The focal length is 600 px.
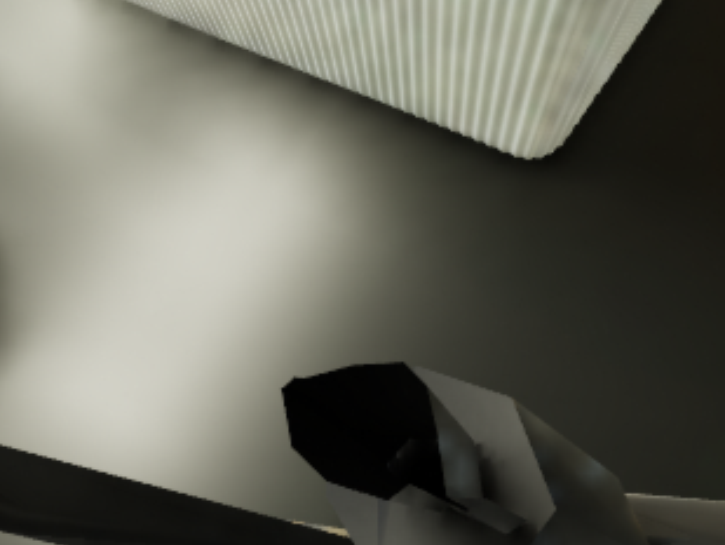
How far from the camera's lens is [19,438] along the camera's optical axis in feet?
0.832

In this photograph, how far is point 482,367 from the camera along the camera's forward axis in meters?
0.256

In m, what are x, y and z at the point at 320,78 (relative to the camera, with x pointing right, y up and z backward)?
(-0.027, 0.106, -0.328)

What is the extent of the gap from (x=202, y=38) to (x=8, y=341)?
0.210m

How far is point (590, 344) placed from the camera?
258mm

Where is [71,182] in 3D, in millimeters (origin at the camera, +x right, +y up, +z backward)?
(-168, 52, -314)

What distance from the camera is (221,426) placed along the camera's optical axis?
9.89 inches

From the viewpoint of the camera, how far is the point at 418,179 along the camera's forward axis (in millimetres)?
296

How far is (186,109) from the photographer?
329 millimetres

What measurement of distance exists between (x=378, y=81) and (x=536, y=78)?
8.2cm

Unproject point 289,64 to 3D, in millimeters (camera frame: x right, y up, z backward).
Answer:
(-44, 115, -327)

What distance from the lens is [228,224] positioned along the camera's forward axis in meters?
0.294

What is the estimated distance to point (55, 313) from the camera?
28.0 cm

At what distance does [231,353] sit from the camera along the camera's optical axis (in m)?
0.265

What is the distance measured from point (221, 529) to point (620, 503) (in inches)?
0.89

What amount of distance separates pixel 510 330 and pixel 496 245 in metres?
0.039
